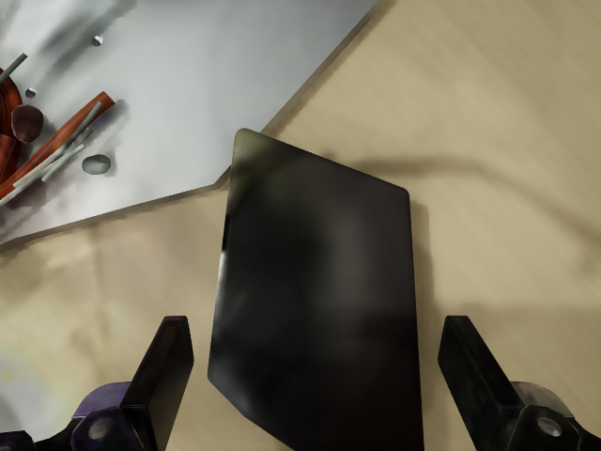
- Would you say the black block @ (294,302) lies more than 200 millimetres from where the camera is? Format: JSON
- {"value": false}
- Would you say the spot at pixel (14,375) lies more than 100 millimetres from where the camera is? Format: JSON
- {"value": true}
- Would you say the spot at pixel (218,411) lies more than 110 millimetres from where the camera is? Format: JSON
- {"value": true}
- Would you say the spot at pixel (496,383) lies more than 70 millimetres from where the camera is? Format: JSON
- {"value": true}
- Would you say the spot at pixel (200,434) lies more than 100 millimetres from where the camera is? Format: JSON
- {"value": true}
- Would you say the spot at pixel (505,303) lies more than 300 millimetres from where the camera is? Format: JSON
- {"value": false}
